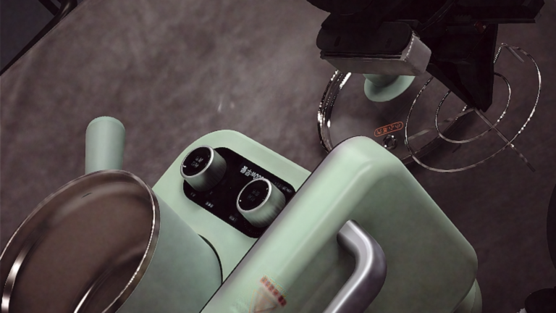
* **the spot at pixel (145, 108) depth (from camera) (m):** 1.87
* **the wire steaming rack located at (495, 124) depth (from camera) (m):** 1.47
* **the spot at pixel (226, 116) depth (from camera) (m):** 1.80
